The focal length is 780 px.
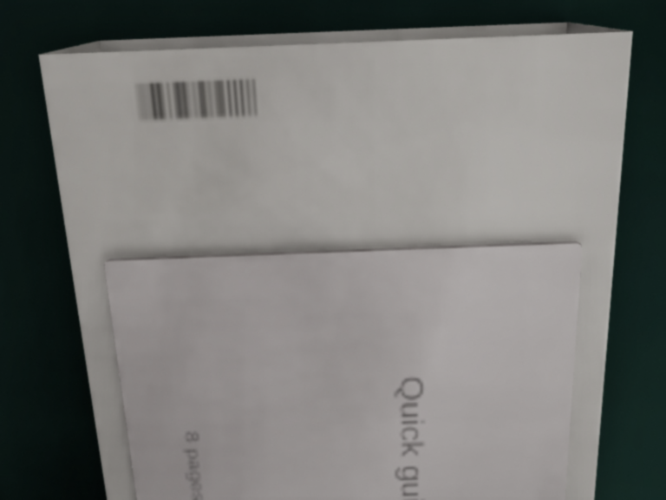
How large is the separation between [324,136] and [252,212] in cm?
1.8

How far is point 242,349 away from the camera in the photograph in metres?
0.143

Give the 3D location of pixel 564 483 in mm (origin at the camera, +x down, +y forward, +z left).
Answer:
(46, 152, -45)

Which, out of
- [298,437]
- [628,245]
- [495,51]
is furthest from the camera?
[628,245]

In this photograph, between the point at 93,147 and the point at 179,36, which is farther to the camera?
the point at 179,36

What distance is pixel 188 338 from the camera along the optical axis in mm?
142

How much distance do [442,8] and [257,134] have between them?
0.181 feet

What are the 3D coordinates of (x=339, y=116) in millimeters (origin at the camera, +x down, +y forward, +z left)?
(-22, 131, -1)

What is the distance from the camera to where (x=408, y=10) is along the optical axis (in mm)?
161

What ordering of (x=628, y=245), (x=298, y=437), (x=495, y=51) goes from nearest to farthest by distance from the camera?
(x=495, y=51) → (x=298, y=437) → (x=628, y=245)

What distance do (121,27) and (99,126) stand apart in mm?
40

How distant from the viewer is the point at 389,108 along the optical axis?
13.1 cm

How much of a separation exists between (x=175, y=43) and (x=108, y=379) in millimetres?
70

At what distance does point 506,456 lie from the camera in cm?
15.0

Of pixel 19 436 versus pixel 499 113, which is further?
pixel 19 436

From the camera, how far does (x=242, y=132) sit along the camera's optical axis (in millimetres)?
132

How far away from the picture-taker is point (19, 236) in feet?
0.577

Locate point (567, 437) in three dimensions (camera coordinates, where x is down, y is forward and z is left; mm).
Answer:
(36, 149, -45)

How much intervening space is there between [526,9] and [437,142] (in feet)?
0.158

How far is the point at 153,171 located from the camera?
13.4 cm

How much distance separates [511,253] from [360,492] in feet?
0.184

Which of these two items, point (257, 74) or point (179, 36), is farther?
point (179, 36)

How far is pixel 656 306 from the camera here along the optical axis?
183 millimetres
